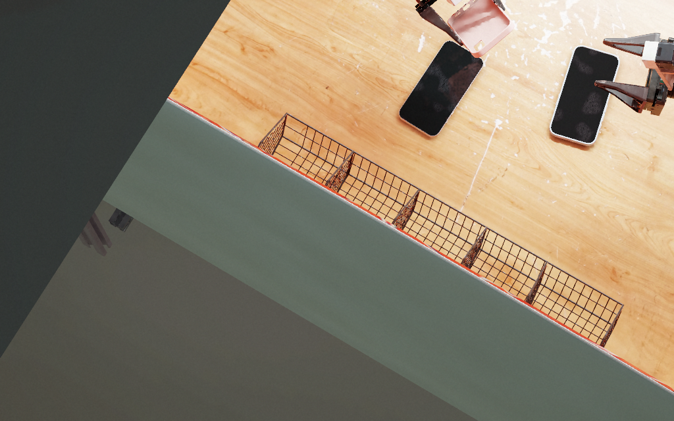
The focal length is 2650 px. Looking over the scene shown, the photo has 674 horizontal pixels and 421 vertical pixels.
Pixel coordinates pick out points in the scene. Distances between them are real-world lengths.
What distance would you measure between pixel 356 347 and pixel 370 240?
84.9 centimetres

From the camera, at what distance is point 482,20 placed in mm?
3906

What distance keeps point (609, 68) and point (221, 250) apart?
0.674 meters

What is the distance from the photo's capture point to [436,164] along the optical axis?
408.0cm

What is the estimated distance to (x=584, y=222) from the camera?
4.049 meters

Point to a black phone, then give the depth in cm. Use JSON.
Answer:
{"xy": [585, 106], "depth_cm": 408.1}

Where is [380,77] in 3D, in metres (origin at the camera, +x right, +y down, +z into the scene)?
(0.067, -0.206, 4.116)

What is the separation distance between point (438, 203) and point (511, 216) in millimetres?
114

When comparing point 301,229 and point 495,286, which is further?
point 301,229

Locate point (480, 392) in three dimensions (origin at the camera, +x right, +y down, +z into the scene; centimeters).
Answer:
(20.4, 25.9, 377.7)

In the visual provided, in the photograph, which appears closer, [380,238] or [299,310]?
[380,238]

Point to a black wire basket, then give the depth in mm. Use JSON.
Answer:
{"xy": [470, 253], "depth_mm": 3698}

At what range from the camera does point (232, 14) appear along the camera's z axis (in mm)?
4150

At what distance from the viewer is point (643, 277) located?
402.5 centimetres

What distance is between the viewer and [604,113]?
4082 mm

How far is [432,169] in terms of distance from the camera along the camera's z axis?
4.078 meters

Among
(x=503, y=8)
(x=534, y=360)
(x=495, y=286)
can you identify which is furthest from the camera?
(x=503, y=8)

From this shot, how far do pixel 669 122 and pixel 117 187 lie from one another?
85.5 cm

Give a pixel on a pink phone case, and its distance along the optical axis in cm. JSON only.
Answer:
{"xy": [496, 27], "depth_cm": 386.3}

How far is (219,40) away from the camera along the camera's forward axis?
4141mm
